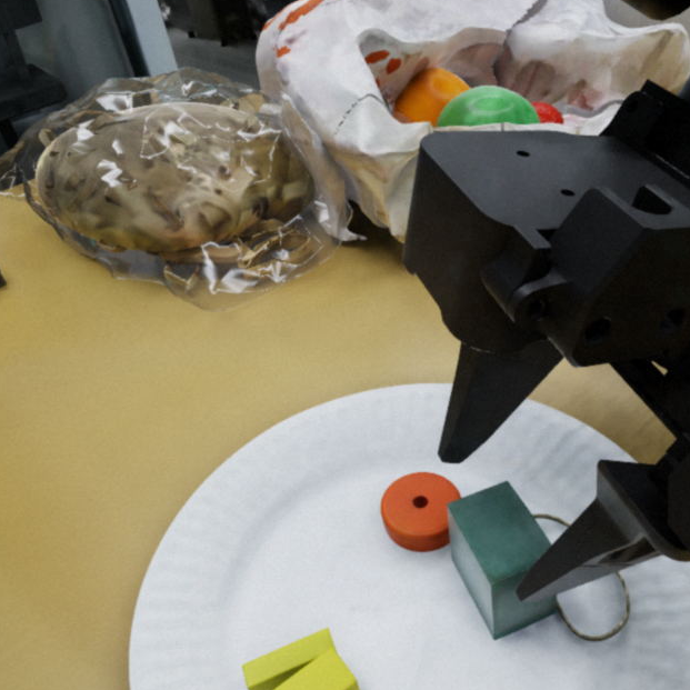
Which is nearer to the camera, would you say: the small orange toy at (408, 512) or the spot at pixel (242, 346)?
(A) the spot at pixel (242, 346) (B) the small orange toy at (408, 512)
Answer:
B
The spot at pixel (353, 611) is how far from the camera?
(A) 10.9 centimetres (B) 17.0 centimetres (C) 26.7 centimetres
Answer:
C
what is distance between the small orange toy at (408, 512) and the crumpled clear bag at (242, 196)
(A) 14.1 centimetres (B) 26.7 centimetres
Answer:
B
